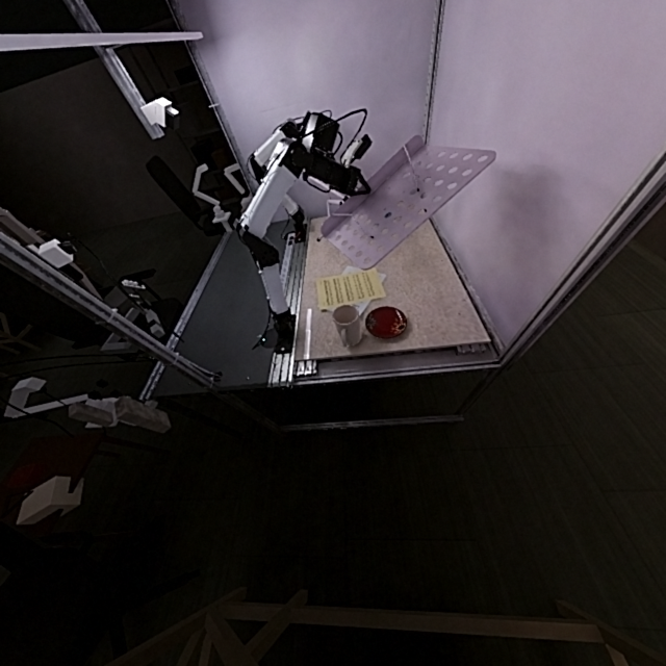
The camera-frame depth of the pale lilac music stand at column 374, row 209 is 26 inches.
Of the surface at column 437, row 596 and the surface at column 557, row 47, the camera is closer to the surface at column 557, row 47.
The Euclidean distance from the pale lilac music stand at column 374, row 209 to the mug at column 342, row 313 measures 14 inches.
